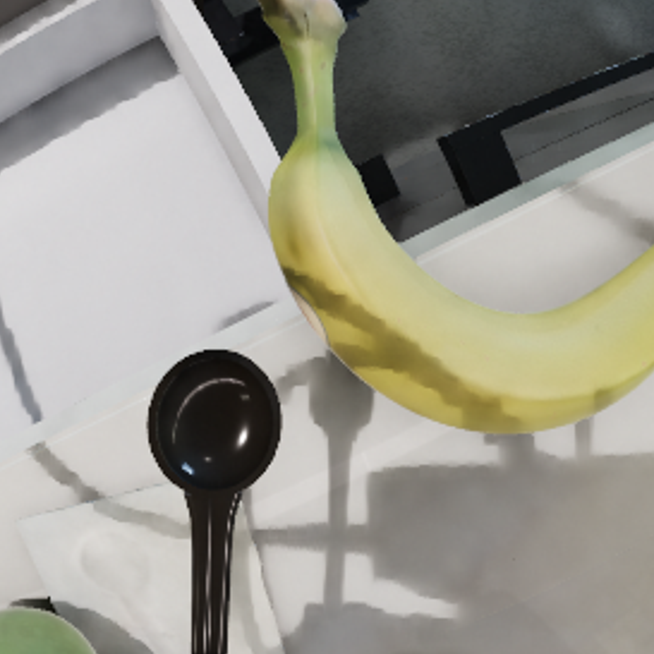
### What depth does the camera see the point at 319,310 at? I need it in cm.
Approximately 16.9cm

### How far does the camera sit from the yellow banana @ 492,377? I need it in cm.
Approximately 17.0cm

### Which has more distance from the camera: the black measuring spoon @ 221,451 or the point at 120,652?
The point at 120,652

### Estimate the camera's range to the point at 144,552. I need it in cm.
Approximately 19.3cm

